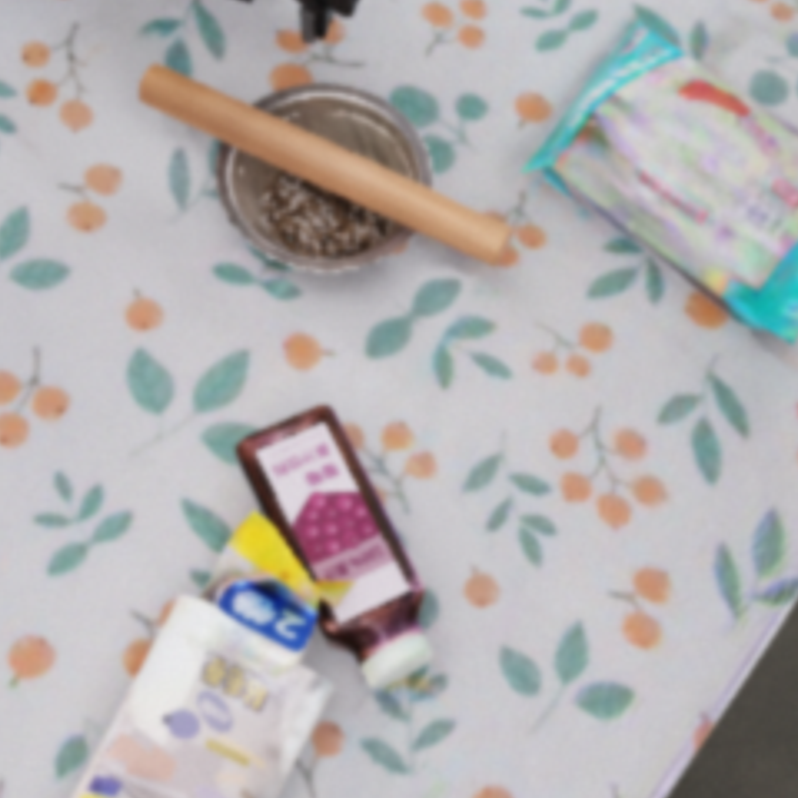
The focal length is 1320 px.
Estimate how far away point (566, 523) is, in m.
0.81
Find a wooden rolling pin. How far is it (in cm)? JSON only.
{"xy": [294, 151], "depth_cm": 79.9}
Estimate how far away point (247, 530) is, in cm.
75.5
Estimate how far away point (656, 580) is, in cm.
81.0
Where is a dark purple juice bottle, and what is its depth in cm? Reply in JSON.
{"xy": [354, 546], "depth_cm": 74.8}
